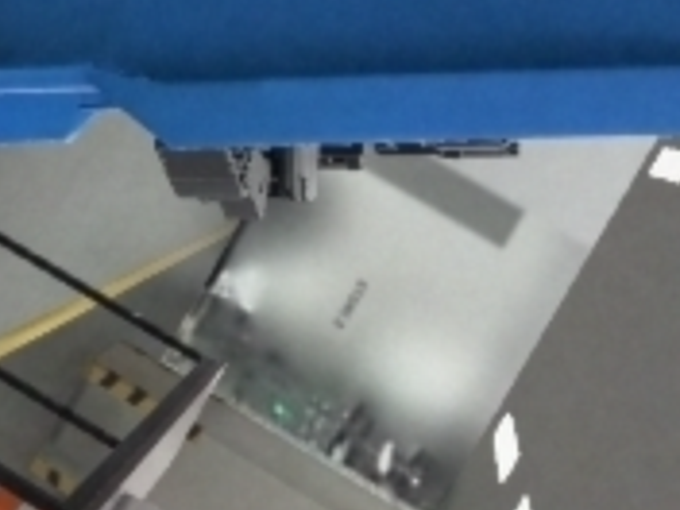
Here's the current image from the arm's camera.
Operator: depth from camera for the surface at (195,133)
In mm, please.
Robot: 179
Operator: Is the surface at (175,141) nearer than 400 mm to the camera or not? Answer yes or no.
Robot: yes
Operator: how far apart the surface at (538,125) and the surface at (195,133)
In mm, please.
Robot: 52
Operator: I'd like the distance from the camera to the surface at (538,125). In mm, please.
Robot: 176
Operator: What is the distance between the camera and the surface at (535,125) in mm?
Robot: 176
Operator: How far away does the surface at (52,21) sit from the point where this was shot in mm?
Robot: 192
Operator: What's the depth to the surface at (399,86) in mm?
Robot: 175
